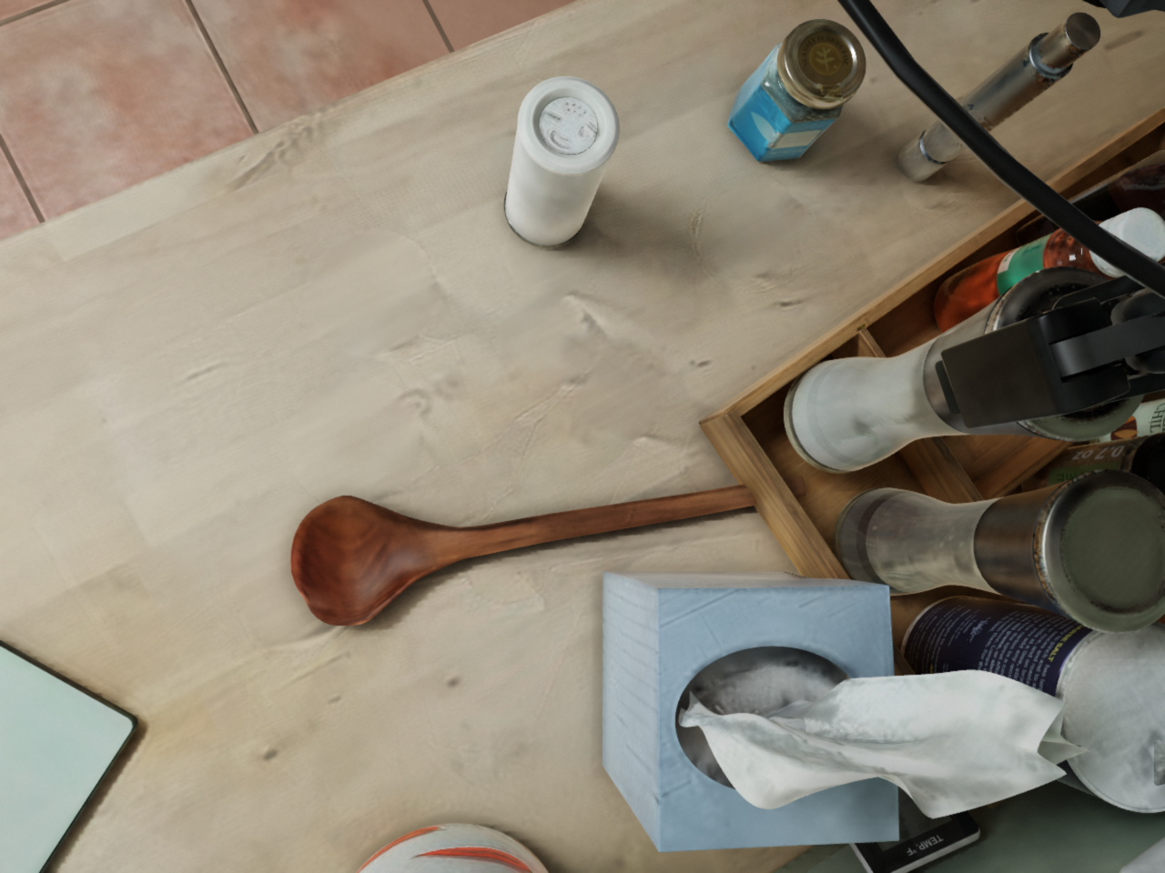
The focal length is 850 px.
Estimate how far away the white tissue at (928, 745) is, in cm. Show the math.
Real span: about 12.2 cm
Endpoints: (717, 761), (1061, 736)
Span in pixels = sqrt((1061 - 717)^2 + (761 - 736)^2) = 345 px
Depth = focal length * real span / span in pixels = 850 * 12.2 / 345 = 30.1 cm
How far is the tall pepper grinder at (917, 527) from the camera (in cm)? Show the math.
Real span: about 5.6 cm
Endpoints: (917, 592), (918, 492)
Span in pixels = sqrt((918 - 917)^2 + (592 - 492)^2) = 100 px
Depth = focal length * real span / span in pixels = 850 * 5.6 / 100 = 47.6 cm
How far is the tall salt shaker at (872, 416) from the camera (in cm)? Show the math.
Real span: about 5.6 cm
Endpoints: (854, 357), (885, 458)
Span in pixels = sqrt((885 - 854)^2 + (458 - 357)^2) = 106 px
Depth = focal length * real span / span in pixels = 850 * 5.6 / 106 = 44.9 cm
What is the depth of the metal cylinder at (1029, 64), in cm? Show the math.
Real span: about 2.5 cm
Endpoints: (1018, 51), (1049, 87)
Span in pixels = sqrt((1049 - 1018)^2 + (87 - 51)^2) = 48 px
Depth = focal length * real span / span in pixels = 850 * 2.5 / 48 = 44.3 cm
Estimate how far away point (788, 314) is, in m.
0.539
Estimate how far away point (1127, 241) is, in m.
0.403
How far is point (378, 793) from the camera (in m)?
0.473
